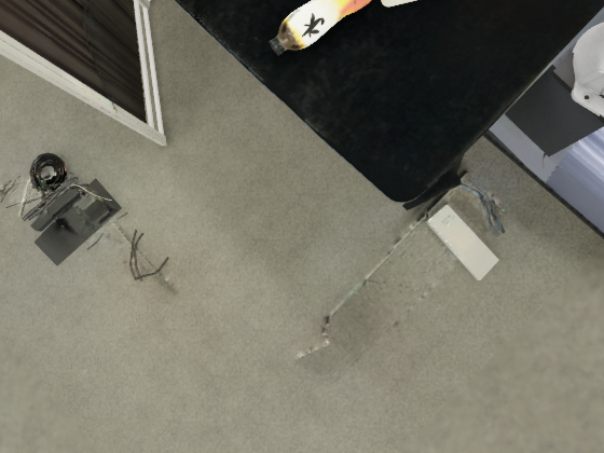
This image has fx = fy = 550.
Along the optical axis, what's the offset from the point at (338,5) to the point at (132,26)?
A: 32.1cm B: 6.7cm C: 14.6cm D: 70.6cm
D
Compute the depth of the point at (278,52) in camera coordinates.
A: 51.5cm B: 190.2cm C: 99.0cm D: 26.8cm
C
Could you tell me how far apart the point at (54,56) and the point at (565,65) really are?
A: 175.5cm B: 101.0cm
B
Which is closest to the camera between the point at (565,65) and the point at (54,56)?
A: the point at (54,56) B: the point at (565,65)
B
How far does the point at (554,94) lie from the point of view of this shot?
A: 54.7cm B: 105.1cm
B
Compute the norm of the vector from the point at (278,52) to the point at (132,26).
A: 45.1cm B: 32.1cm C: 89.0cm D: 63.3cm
C
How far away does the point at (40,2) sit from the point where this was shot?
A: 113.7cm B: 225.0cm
A
